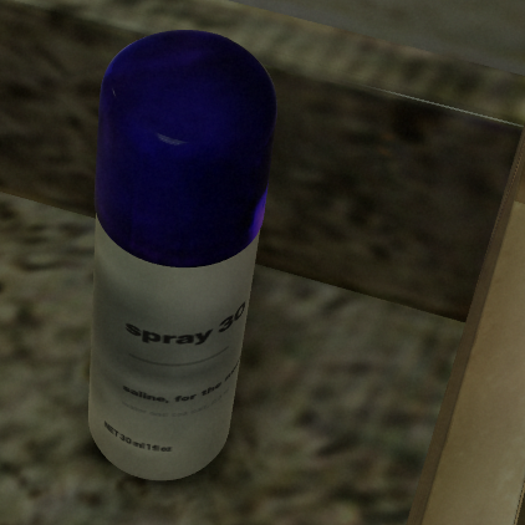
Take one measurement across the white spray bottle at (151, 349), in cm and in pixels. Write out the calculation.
Actual span: about 3.5 cm
Edges: (91, 343), (239, 358)
Apparent span = sqrt((239 - 91)^2 + (358 - 343)^2) = 149 px
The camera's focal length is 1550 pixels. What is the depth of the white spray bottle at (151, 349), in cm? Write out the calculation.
Depth = focal length * actual span / apparent span = 1550 * 3.5 / 149 = 36.4 cm
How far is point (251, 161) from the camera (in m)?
0.305
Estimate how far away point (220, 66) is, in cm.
31.1
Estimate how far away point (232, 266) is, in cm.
32.6
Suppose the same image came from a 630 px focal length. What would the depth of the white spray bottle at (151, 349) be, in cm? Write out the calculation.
Depth = focal length * actual span / apparent span = 630 * 3.5 / 149 = 14.8 cm
